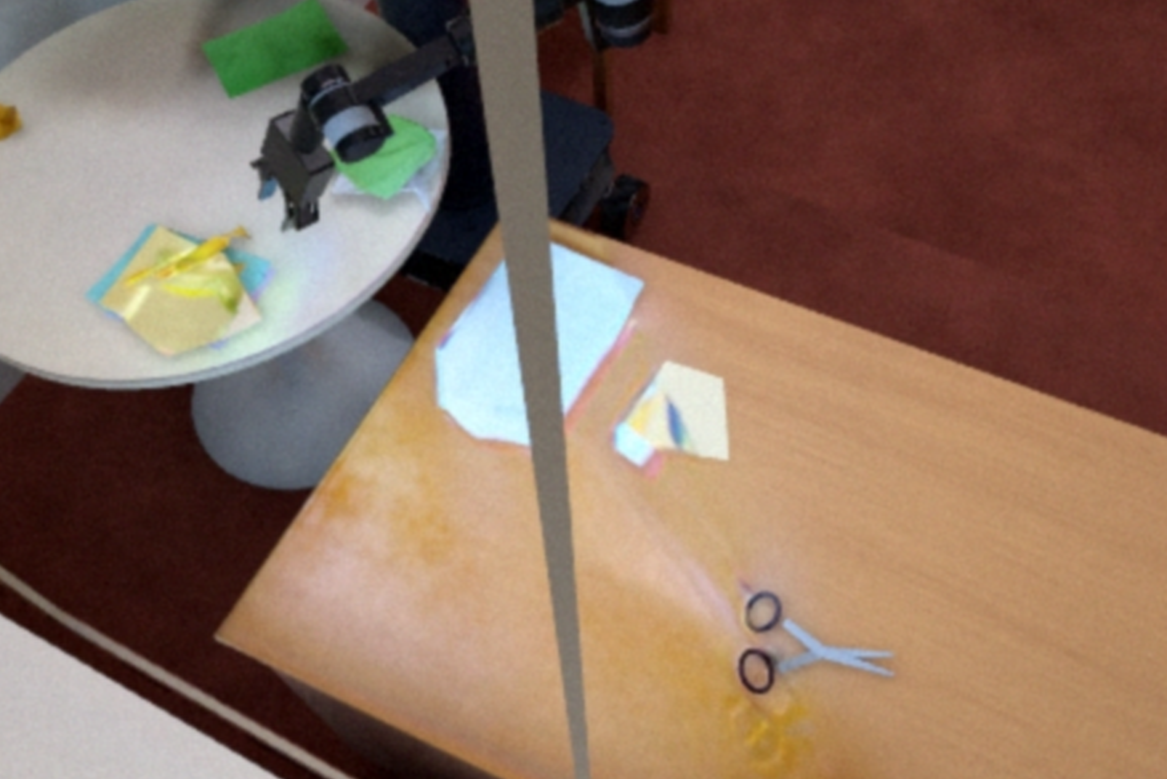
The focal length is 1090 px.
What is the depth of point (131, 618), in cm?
205.1
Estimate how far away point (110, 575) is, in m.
2.098
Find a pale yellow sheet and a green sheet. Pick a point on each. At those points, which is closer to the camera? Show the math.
Pale yellow sheet: pixel (198, 320), depth ≈ 153.4 cm
Green sheet: pixel (243, 51), depth ≈ 184.0 cm
Depths: 153.4 < 184.0
Closer: pale yellow sheet
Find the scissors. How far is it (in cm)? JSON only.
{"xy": [849, 658], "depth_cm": 129.3}
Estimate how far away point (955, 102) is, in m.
2.767
